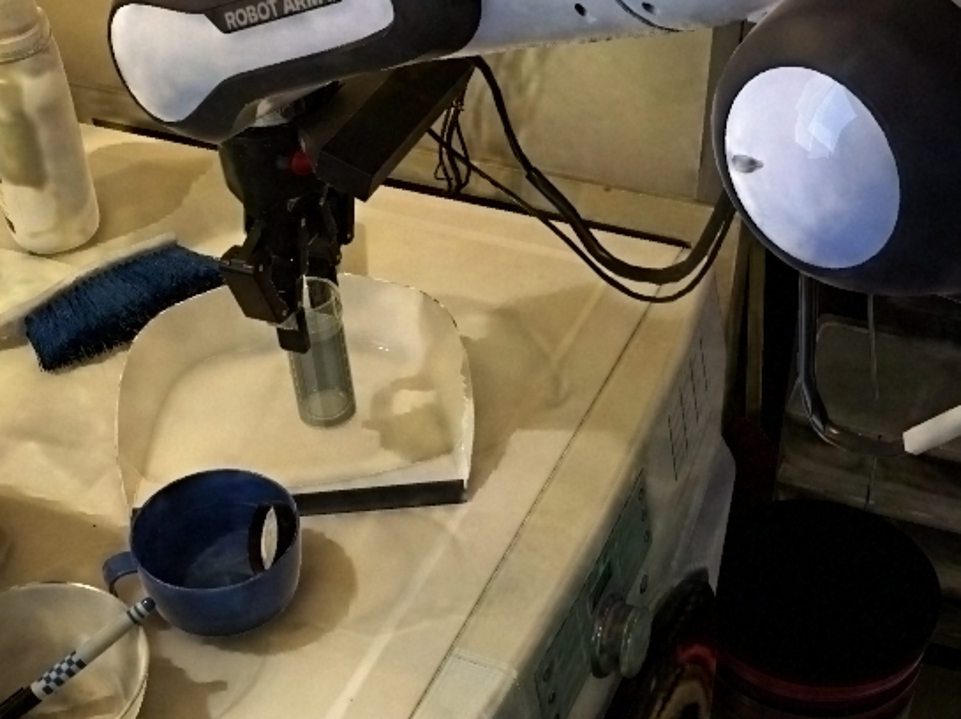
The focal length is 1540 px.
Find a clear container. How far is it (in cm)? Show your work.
Pixel: (309, 370)
Endpoints: (307, 276), (328, 429)
Size in pixels = √((328 − 307)² + (429 − 276)²) = 154 px
Physical size ≈ 11.0 cm
Depth = focal length × physical size ÷ size in pixels = 1540 × 11.0 ÷ 154 = 110.0 cm
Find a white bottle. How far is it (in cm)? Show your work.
Pixel: (53, 196)
Endpoints: (12, 63), (61, 250)
Size in pixels = √((61 − 12)² + (250 − 63)²) = 193 px
Physical size ≈ 16.1 cm
Depth = focal length × physical size ÷ size in pixels = 1540 × 16.1 ÷ 193 = 128.5 cm
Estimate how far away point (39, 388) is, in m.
1.152
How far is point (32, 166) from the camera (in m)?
1.222
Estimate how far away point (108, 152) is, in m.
1.398
